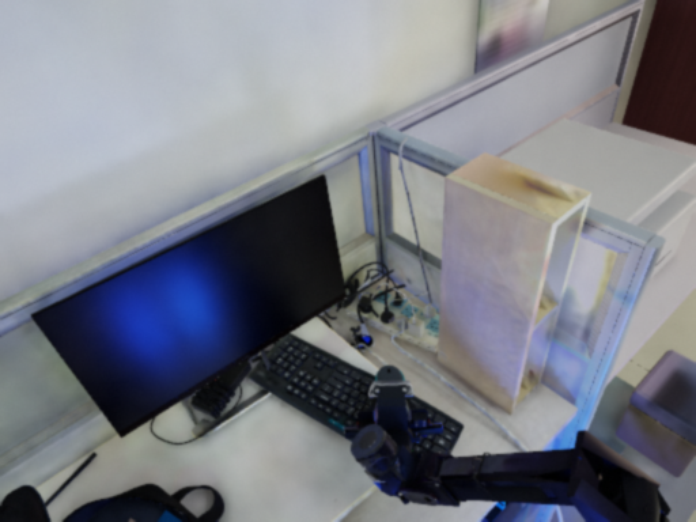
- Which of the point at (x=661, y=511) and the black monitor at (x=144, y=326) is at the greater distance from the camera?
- In terms of distance to the camera, between the point at (x=661, y=511) and the black monitor at (x=144, y=326) the larger belongs to the black monitor at (x=144, y=326).
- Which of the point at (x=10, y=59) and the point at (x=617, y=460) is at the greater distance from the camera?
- In terms of distance to the camera, between the point at (x=10, y=59) and the point at (x=617, y=460) the larger belongs to the point at (x=10, y=59).
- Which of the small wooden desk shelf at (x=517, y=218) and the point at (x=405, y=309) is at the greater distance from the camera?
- In terms of distance to the camera, between the small wooden desk shelf at (x=517, y=218) and the point at (x=405, y=309) the larger belongs to the point at (x=405, y=309).
